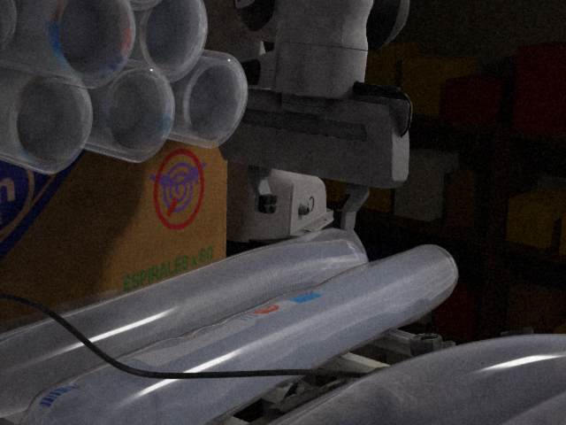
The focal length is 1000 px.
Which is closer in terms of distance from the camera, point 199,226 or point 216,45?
point 199,226

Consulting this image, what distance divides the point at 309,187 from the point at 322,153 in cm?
55.3

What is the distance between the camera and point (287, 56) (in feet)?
3.017

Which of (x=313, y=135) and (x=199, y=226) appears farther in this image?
(x=199, y=226)

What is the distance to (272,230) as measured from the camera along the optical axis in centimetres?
142.8

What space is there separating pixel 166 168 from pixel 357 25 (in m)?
0.265

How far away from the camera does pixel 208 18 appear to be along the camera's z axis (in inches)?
54.76

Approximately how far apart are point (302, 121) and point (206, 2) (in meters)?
0.498

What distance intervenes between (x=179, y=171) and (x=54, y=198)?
0.175m

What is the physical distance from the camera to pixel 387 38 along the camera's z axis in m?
1.034

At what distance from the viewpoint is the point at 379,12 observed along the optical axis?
3.320 feet

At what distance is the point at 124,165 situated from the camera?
3.293 feet

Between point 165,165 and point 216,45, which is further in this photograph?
point 216,45

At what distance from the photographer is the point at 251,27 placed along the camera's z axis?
1003 mm

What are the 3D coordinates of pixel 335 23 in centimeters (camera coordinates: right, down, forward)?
(4.8, -17.1, 90.8)

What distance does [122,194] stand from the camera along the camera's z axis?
39.66 inches

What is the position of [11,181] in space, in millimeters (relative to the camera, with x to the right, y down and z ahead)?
(-241, -27, 892)
